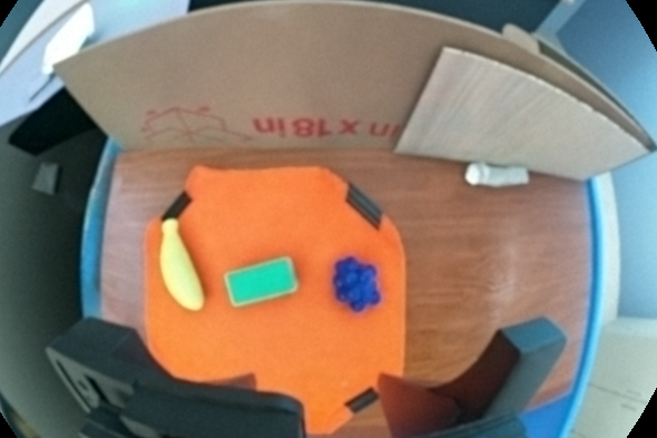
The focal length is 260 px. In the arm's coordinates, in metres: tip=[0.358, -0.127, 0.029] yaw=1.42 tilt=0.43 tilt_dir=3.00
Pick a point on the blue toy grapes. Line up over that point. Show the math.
Blue toy grapes: at (349, 286)
Going straight down, the gripper lands at: (317, 332)
Gap right in the image ≈ 0.029 m
Gap up in the image ≈ 0.050 m
Image right, in the arm's axes = (cos(yaw), sin(yaw)) = (cos(1.42), sin(1.42)) = (0.150, 0.989)
Image up, in the arm's axes = (-sin(yaw), cos(yaw)) = (-0.989, 0.150)
Move = gap right × image right + gap up × image up = 0.029 × (0.150, 0.989) + 0.050 × (-0.989, 0.150) = (-0.045, 0.036) m
Target = tip + move = (0.358, -0.127) + (-0.045, 0.036) = (0.313, -0.091) m
Length of the move = √((-0.045)² + 0.036²) = 0.058 m
Lined up already (within 0.02 m)? 0.058 ≥ 0.02, so no
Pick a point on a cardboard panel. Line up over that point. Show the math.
Cardboard panel: at (130, 86)
Going straight down, the gripper lands at: (317, 332)
Gap right in the image ≈ -0.173 m
Gap up in the image ≈ 0.220 m
Image right, in the arm's axes = (cos(yaw), sin(yaw)) = (cos(1.42), sin(1.42)) = (0.150, 0.989)
Image up, in the arm's axes = (-sin(yaw), cos(yaw)) = (-0.989, 0.150)
Move = gap right × image right + gap up × image up = -0.173 × (0.150, 0.989) + 0.220 × (-0.989, 0.150) = (-0.244, -0.138) m
Target = tip + move = (0.358, -0.127) + (-0.244, -0.138) = (0.114, -0.265) m
Length of the move = √((-0.244)² + (-0.138)²) = 0.280 m
Lined up already (within 0.02 m)? 0.280 ≥ 0.02, so no
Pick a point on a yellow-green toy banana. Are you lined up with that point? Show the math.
Yellow-green toy banana: at (187, 292)
Going straight down, the gripper lands at: (317, 332)
Gap right in the image ≈ -0.125 m
Gap up in the image ≈ 0.040 m
Image right, in the arm's axes = (cos(yaw), sin(yaw)) = (cos(1.42), sin(1.42)) = (0.150, 0.989)
Image up, in the arm's axes = (-sin(yaw), cos(yaw)) = (-0.989, 0.150)
Move = gap right × image right + gap up × image up = -0.125 × (0.150, 0.989) + 0.040 × (-0.989, 0.150) = (-0.058, -0.118) m
Target = tip + move = (0.358, -0.127) + (-0.058, -0.118) = (0.300, -0.245) m
Length of the move = √((-0.058)² + (-0.118)²) = 0.131 m
Lined up (within 0.02 m)? 0.131 ≥ 0.02, so no
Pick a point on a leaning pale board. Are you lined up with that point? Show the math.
Leaning pale board: at (545, 123)
Going straight down, the gripper lands at: (317, 332)
Gap right in the image ≈ 0.230 m
Gap up in the image ≈ 0.201 m
Image right, in the arm's axes = (cos(yaw), sin(yaw)) = (cos(1.42), sin(1.42)) = (0.150, 0.989)
Image up, in the arm's axes = (-sin(yaw), cos(yaw)) = (-0.989, 0.150)
Move = gap right × image right + gap up × image up = 0.230 × (0.150, 0.989) + 0.201 × (-0.989, 0.150) = (-0.164, 0.258) m
Target = tip + move = (0.358, -0.127) + (-0.164, 0.258) = (0.194, 0.131) m
Length of the move = √((-0.164)² + 0.258²) = 0.306 m
Lined up (within 0.02 m)? 0.306 ≥ 0.02, so no
